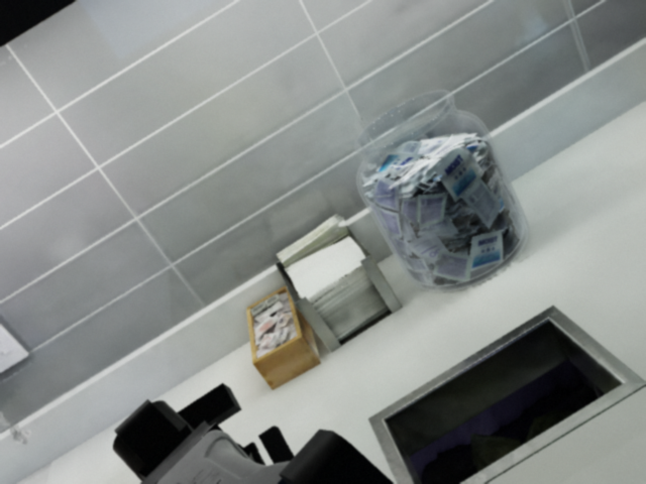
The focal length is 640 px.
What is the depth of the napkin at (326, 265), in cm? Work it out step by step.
Real size ≈ 12.2 cm
Edges: (293, 285), (359, 247)
Size in pixels = √((359 - 293)² + (285 - 247)²) = 76 px
Depth = focal length · real size / size in pixels = 640 · 12.2 / 76 = 102.7 cm
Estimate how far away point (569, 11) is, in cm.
109.2
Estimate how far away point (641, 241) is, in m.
0.868
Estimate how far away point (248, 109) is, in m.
1.034
